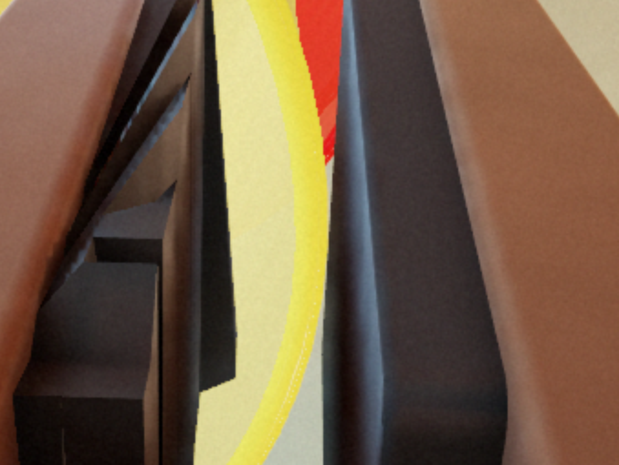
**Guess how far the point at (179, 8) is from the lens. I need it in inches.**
Its depth is about 2 in.

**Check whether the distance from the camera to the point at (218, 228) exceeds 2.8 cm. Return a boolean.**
True

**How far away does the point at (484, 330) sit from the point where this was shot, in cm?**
3 cm, roughly.

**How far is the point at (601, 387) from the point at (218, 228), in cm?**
Somewhere around 4 cm.

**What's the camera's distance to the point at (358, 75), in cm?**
Around 5 cm.

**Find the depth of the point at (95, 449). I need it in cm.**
Roughly 3 cm from the viewpoint.

